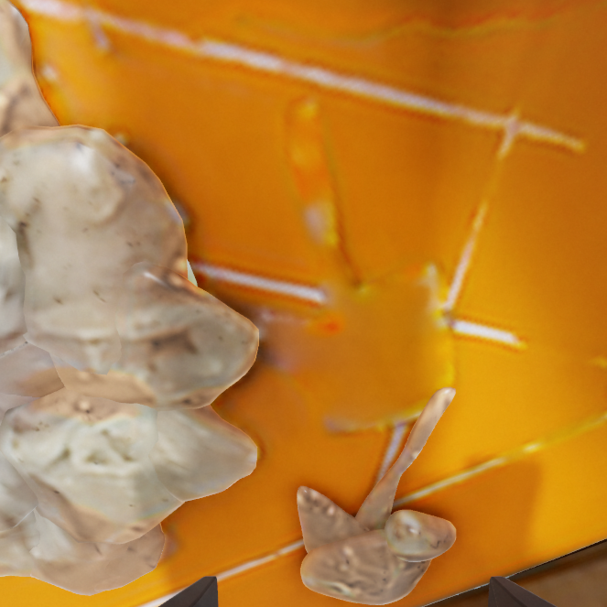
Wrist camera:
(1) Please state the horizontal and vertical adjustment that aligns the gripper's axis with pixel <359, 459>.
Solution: right by 0.1 in; up by 0.6 in
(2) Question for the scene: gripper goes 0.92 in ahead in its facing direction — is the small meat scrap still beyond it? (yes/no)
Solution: yes
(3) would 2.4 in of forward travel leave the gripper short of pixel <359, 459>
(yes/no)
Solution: no
